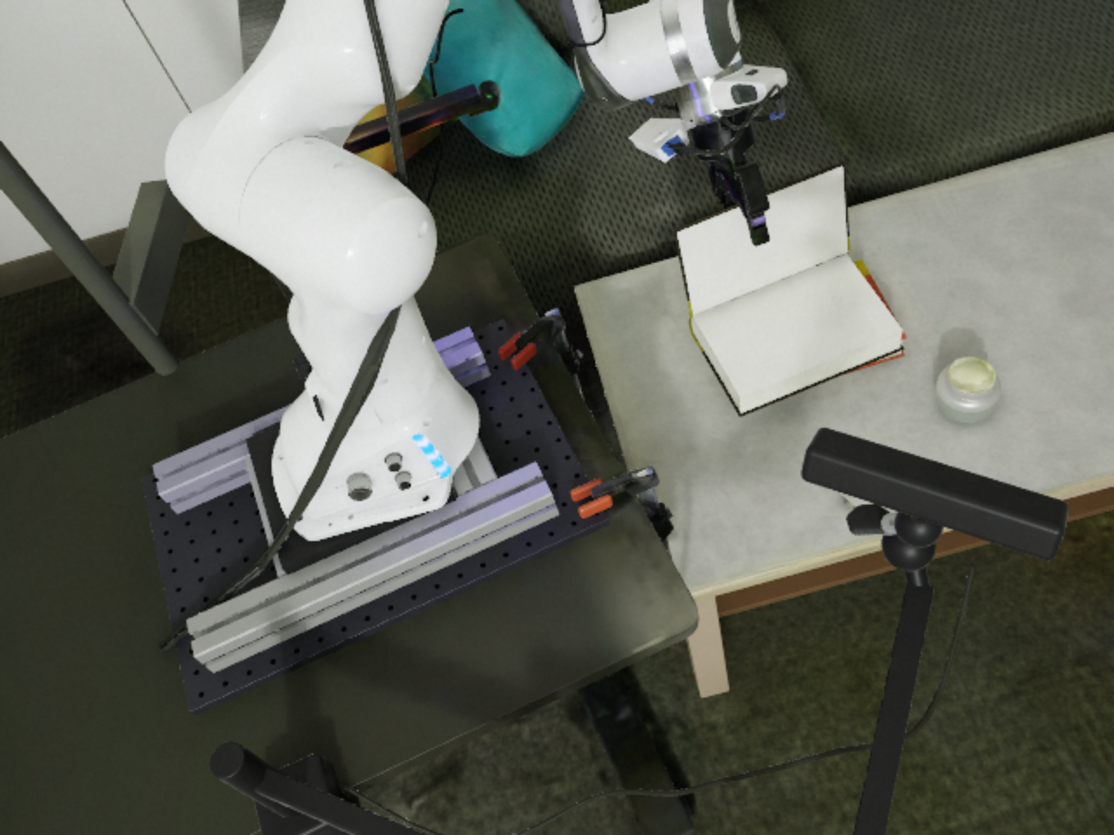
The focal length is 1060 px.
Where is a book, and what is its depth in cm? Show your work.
Pixel: (780, 350)
Edges: (689, 329), (854, 264)
Apparent size = √((854 - 689)² + (329 - 264)²) = 177 px
Real size ≈ 24.5 cm
Distance from the camera = focal length · real size / apparent size = 1060 · 24.5 / 177 = 146.7 cm
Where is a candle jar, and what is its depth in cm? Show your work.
Pixel: (959, 402)
Edges: (968, 357), (968, 422)
Apparent size = 422 - 357 = 65 px
Real size ≈ 8.6 cm
Distance from the camera = focal length · real size / apparent size = 1060 · 8.6 / 65 = 140.2 cm
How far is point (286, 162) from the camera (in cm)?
78.3
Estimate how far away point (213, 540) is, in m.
1.154
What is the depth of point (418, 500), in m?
1.058
